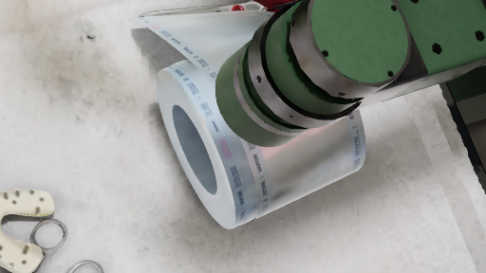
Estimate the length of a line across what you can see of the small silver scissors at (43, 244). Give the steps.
Actual size ≈ 2.6 cm
Edges: (31, 232), (54, 254)
Size in the image = √((54 − 31)² + (254 − 232)²) = 32 px
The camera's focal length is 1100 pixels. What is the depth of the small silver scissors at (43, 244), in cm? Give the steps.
Depth = focal length × actual size ÷ size in the image = 1100 × 2.6 ÷ 32 = 89.4 cm
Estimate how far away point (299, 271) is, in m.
0.896
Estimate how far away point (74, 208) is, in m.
0.902
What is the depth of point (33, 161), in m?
0.914
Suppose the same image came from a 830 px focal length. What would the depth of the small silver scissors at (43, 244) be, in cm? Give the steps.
Depth = focal length × actual size ÷ size in the image = 830 × 2.6 ÷ 32 = 67.4 cm
